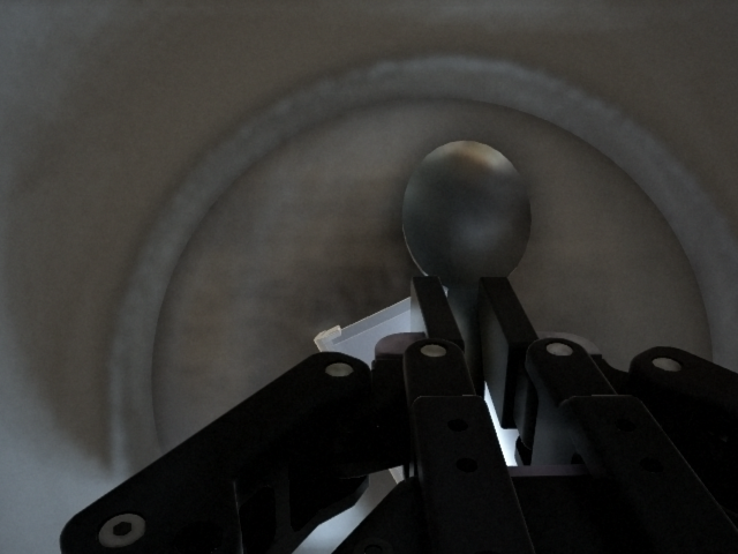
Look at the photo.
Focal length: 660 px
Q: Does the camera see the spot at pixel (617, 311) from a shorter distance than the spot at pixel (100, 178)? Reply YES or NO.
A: NO.
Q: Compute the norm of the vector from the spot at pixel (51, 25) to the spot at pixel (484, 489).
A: About 9 cm.
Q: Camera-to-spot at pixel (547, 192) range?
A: About 21 cm.
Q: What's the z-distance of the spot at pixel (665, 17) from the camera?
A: About 14 cm.
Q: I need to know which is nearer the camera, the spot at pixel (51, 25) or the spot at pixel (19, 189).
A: The spot at pixel (51, 25).
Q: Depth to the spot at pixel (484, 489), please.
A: About 8 cm.
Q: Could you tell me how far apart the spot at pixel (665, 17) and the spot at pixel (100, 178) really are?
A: About 13 cm.
